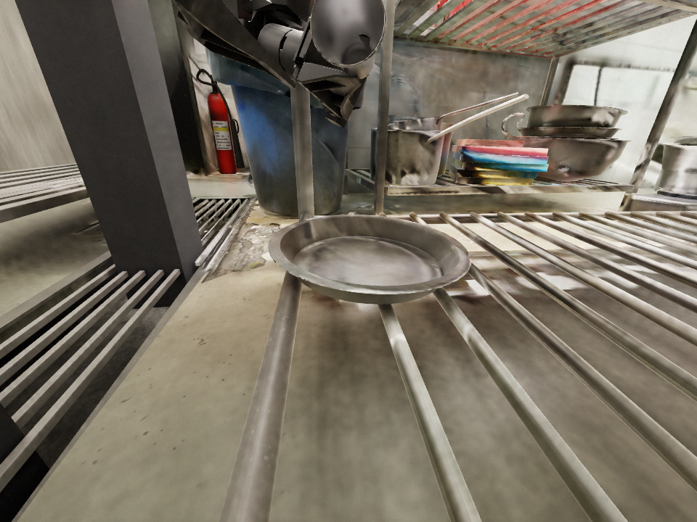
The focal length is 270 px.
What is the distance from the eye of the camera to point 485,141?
0.973 metres

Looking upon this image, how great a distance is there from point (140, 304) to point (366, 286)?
0.695 metres

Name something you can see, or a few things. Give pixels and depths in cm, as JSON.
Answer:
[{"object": "blue cutting board", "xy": [528, 159], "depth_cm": 94.4}, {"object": "round shallow metal dish", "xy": [329, 264], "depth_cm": 37.9}, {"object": "steel saucepan", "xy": [420, 123], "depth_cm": 85.0}, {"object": "small steel cup", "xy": [337, 25], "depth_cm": 25.2}]

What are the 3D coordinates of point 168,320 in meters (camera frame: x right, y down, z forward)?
(-0.309, 0.105, 0.479)

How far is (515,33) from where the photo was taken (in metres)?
1.123

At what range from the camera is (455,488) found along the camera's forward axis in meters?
0.144

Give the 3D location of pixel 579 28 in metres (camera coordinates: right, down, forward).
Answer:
(0.951, -0.952, 1.064)

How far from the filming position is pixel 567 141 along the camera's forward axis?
3.276 ft

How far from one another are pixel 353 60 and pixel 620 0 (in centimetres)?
120.3

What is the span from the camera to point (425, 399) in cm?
19.3

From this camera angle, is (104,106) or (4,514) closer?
(4,514)

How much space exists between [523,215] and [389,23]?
0.612m

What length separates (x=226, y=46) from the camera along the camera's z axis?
0.723ft

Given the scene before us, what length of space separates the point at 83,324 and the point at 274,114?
71.2cm

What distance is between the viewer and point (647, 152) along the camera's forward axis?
1045 mm

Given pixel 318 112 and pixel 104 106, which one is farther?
pixel 318 112

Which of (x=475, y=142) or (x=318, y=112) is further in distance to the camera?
(x=475, y=142)

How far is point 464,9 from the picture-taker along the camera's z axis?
94.9 cm
